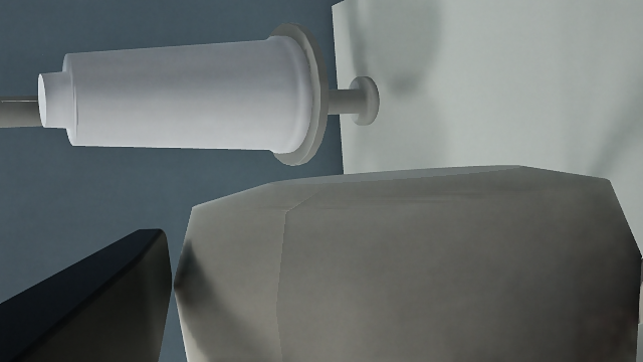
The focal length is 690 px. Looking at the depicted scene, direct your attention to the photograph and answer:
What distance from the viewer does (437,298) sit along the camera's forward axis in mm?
83

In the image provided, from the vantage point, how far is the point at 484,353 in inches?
3.30

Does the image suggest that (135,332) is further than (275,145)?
No

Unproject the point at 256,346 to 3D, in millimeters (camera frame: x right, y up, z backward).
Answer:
(-9, -22, -91)

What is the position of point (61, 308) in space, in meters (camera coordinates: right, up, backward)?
(-0.029, -0.014, -0.076)

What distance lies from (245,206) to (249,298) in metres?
0.015

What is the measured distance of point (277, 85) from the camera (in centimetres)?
33.7

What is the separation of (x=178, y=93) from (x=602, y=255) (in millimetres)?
252

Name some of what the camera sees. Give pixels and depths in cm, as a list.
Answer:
- white cone [213, 85]: 32.4 cm

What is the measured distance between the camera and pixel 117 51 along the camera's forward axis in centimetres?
31.9

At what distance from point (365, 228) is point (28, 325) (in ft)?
0.131

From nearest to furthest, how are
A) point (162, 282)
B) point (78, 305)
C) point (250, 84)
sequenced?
point (78, 305) < point (162, 282) < point (250, 84)

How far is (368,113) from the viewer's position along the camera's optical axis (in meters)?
0.443

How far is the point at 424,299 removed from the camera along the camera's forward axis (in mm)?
83

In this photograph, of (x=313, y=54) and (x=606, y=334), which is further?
(x=313, y=54)

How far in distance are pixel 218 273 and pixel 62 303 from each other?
0.077 feet

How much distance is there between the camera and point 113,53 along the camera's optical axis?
1.036 ft

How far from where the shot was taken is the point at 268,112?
33.7 centimetres
